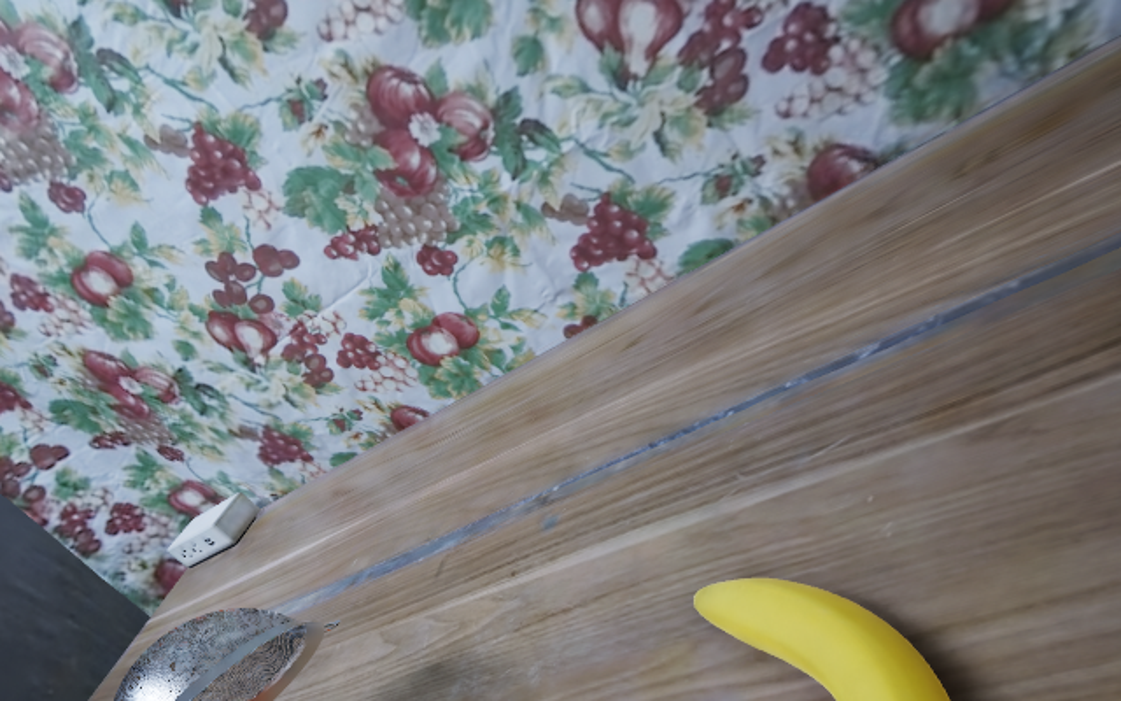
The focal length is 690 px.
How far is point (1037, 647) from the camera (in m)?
0.261
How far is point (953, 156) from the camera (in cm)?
55.4
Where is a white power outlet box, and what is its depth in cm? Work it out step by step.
Pixel: (230, 523)
Opposite edges: (173, 555), (258, 506)
Size in the image = sqrt((258 - 173)^2 + (555 - 506)^2) = 98 px
Real size: about 15.8 cm
Depth = focal length * real size / size in the image = 690 * 15.8 / 98 = 111.2 cm
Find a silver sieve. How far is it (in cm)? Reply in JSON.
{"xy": [190, 633], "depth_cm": 39.6}
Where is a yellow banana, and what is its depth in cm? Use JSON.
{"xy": [890, 663], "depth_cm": 25.7}
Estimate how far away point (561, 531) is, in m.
0.519
